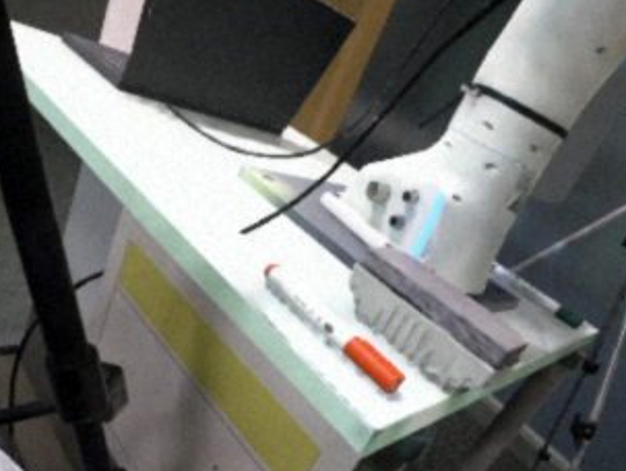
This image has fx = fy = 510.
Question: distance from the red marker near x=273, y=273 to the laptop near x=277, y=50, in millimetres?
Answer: Approximately 559 millimetres.

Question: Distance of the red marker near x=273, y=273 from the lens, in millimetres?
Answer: It's about 387 millimetres away.

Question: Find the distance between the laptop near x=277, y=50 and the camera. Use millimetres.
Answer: Close to 842 millimetres.

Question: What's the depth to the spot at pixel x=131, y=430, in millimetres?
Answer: 442 millimetres, roughly.

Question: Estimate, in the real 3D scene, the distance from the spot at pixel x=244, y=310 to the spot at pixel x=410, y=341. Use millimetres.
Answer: About 127 millimetres, straight-line.

